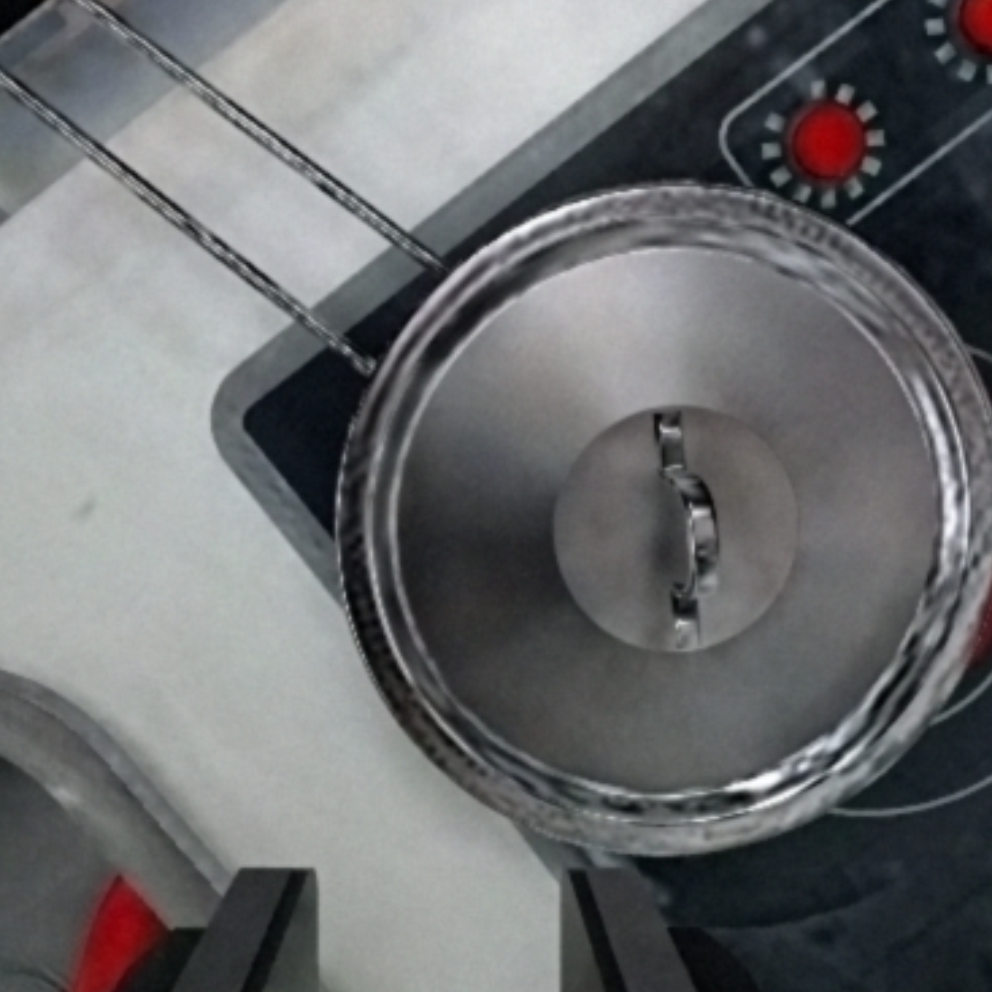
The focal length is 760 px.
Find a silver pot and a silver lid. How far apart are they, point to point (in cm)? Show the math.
Silver pot: at (20, 90), depth ≈ 10.1 cm
Silver lid: at (636, 604), depth ≈ 10.9 cm
Difference across the image ≈ 10.9 cm
Depth difference = 10.9 − 10.1 = 0.8 cm
Straight-line distance = √(difference across the image² + depth difference²) = √(10.9² + 0.8²) = 10.9 cm
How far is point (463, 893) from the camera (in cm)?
14.7
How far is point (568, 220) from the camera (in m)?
0.10
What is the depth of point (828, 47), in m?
0.14
